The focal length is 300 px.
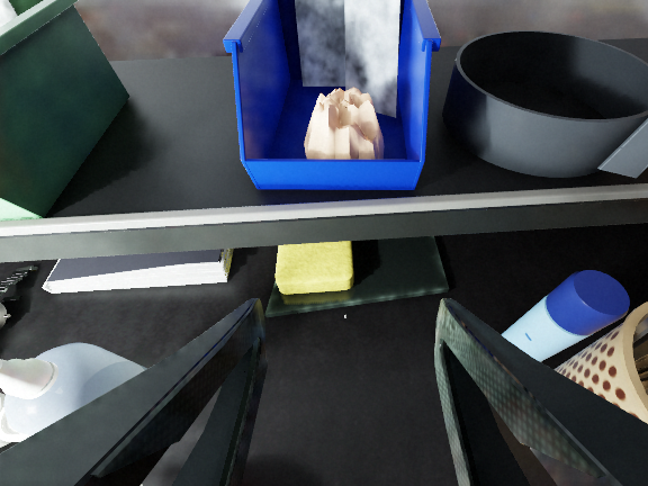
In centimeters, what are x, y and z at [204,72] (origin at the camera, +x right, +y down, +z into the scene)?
(-12.1, -17.6, 32.2)

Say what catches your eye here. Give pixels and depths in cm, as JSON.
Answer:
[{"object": "dark grey round container", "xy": [561, 151], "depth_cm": 17.7}, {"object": "blue capped cylinder", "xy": [550, 335], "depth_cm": 20.6}]

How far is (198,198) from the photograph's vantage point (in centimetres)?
21.0

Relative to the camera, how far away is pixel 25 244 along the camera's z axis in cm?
24.0

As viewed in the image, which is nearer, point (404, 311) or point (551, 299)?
point (551, 299)

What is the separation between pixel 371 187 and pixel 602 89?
220 mm

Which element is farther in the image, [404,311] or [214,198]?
[404,311]

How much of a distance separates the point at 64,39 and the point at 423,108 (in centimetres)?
26.1

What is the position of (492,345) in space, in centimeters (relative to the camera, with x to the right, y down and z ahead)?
(3.8, 2.3, 6.3)

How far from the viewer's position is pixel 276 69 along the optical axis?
0.243 meters

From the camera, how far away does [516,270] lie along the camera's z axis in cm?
34.7

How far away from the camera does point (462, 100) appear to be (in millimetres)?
205

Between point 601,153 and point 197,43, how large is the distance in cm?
39.2

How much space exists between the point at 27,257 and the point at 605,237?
61.1cm

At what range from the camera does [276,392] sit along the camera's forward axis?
0.298 metres

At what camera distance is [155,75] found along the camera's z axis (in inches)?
12.75

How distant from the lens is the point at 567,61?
23.9 centimetres

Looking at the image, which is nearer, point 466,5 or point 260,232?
point 260,232
